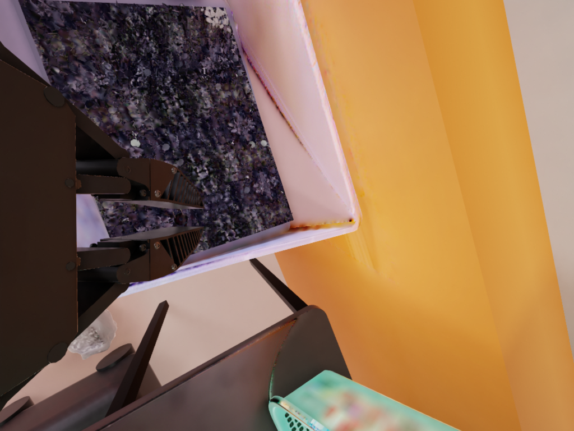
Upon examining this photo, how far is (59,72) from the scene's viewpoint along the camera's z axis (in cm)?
25.9

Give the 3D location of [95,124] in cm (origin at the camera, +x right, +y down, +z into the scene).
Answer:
(-7.7, -3.6, 8.9)

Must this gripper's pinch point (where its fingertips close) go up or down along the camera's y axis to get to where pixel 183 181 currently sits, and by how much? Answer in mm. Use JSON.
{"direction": "up", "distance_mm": 24}

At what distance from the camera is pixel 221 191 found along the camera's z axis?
0.310 meters

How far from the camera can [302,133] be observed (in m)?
0.300

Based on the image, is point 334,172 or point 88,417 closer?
point 334,172

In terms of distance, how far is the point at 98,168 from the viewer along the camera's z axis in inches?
3.83

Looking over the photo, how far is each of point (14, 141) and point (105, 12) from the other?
36.6cm

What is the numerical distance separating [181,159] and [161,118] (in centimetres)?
5.8

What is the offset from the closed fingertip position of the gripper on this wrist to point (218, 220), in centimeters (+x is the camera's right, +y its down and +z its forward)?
(-1.5, 0.5, 12.7)

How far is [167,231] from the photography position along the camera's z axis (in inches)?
5.85

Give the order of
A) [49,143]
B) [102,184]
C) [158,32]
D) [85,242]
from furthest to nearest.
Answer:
[158,32]
[85,242]
[102,184]
[49,143]

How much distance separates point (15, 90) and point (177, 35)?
34.1cm

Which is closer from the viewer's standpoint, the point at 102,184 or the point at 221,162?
the point at 102,184

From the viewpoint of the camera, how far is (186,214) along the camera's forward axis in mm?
290

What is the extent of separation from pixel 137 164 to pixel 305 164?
23.4 cm

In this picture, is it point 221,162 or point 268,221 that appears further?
point 268,221

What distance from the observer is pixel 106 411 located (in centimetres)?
55.8

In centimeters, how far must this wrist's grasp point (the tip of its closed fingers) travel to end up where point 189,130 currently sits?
17.2

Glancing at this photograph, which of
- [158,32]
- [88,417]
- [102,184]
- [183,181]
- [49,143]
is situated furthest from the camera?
[88,417]

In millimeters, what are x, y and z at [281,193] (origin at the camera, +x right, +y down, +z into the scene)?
(-9, -34, 355)

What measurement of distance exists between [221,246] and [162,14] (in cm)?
32.6

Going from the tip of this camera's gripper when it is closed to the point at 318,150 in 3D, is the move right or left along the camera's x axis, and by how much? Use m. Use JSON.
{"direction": "right", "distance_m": 0.120}

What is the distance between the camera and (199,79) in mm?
306

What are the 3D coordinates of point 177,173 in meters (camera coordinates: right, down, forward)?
(-0.071, -0.027, 0.144)

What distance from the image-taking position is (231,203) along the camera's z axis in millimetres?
311

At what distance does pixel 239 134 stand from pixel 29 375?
1.035 feet
